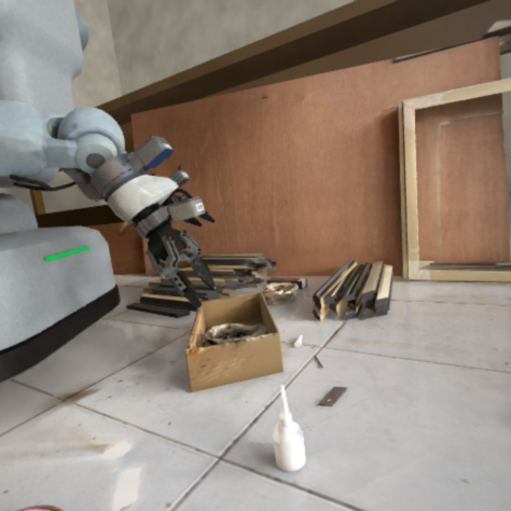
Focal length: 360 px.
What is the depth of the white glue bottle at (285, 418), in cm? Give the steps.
Actual span ≈ 8.5 cm
Opposite edges: (282, 385), (292, 471)
Span in the image = √((292 - 282)² + (471 - 385)²) = 87 px
Depth = focal length × actual span / span in the image = 360 × 8.5 / 87 = 35.2 cm
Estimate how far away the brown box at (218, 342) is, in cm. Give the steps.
Actual span ≈ 14.2 cm
Opposite edges: (185, 349), (278, 332)
Span in the image = √((278 - 185)² + (349 - 332)²) = 95 px
Depth = focal length × actual span / span in the image = 360 × 14.2 / 95 = 53.8 cm
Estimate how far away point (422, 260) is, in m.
1.015
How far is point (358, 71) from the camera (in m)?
1.056
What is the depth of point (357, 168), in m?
1.079
